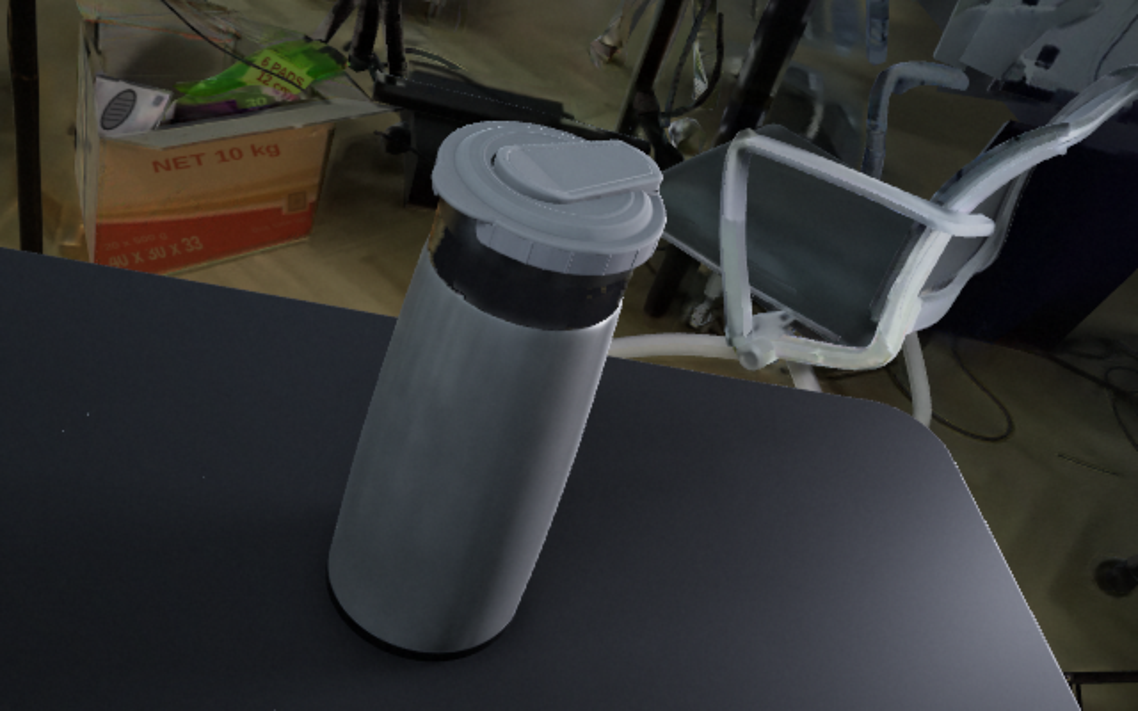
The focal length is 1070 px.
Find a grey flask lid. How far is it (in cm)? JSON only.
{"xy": [573, 221], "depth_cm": 36.8}
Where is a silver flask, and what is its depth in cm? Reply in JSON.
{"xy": [459, 583], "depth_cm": 46.2}
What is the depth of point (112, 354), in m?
0.587
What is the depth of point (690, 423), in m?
0.689
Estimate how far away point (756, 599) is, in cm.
58.8
